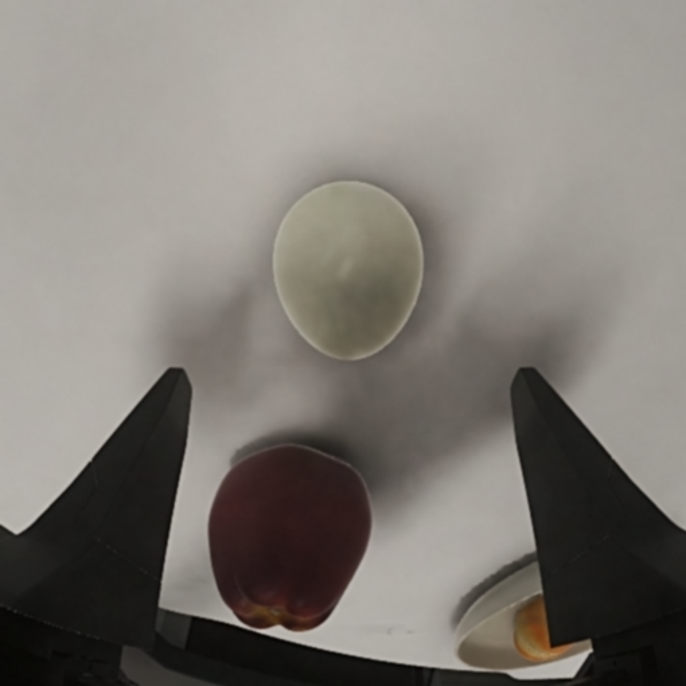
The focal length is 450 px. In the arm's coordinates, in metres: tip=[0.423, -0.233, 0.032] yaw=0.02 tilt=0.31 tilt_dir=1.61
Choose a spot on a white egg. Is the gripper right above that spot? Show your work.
White egg: at (332, 261)
Where the gripper would land: (351, 338)
Gap right in the picture ≈ -0.004 m
Gap up in the picture ≈ 0.025 m
Picture right, in the arm's axes = (cos(yaw), sin(yaw)) = (cos(0.02), sin(0.02)) = (1.000, 0.020)
Picture up, in the arm's axes = (-sin(yaw), cos(yaw)) = (-0.020, 1.000)
Move = gap right * picture right + gap up * picture up = -0.004 * (1.000, 0.020) + 0.025 * (-0.020, 1.000) = (-0.005, 0.025) m
Goal = tip + move = (0.423, -0.233) + (-0.005, 0.025) = (0.418, -0.208) m
Distance to move = sqrt((-0.005)^2 + 0.025^2) = 0.025 m
Lined up (within 0.02 m)? 0.025 >= 0.02, so no
